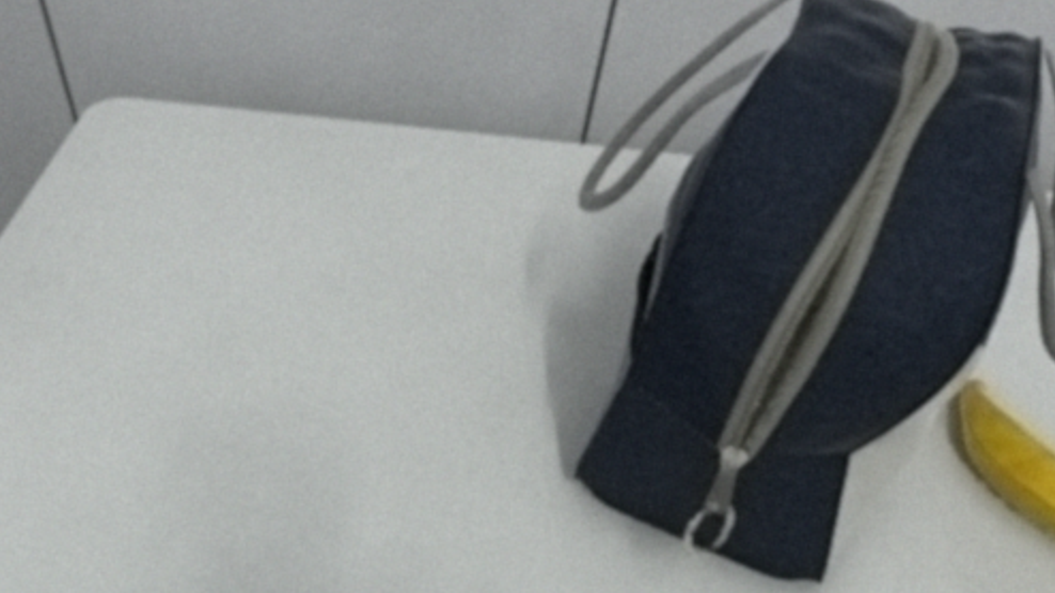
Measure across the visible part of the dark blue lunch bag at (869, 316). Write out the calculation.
Real size ≈ 25.0 cm
Opposite edges: (785, 579), (963, 27)
Size in pixels = √((963 - 785)² + (579 - 27)²) = 580 px
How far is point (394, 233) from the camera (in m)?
0.554
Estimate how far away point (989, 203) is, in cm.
28.4
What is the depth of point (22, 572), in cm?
36.2
